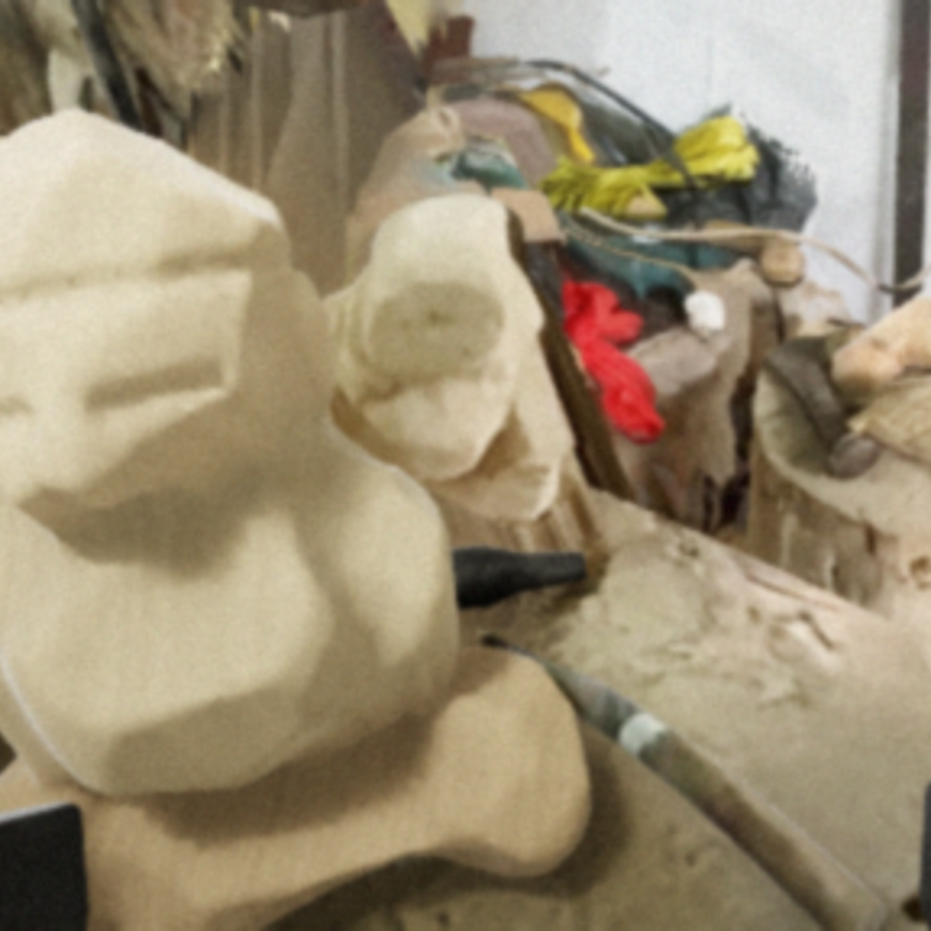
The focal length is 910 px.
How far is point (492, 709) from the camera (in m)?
0.211
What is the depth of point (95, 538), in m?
0.165
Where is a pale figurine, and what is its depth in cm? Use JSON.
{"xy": [179, 657], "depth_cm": 16.6}
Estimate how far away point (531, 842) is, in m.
0.204
